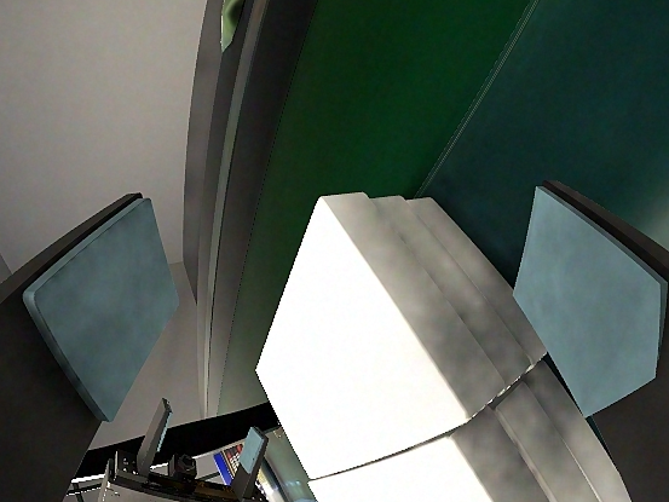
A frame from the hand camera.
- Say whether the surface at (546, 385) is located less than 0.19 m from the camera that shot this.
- yes
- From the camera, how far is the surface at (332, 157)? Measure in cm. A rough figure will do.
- It's roughly 27 cm from the lens.
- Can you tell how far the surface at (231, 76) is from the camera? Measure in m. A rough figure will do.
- That's 0.42 m.
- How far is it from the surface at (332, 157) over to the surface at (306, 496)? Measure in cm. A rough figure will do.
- roughly 57 cm
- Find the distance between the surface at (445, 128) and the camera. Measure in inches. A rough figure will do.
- Depth: 7 in.
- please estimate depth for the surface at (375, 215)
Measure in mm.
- About 148 mm from the camera.
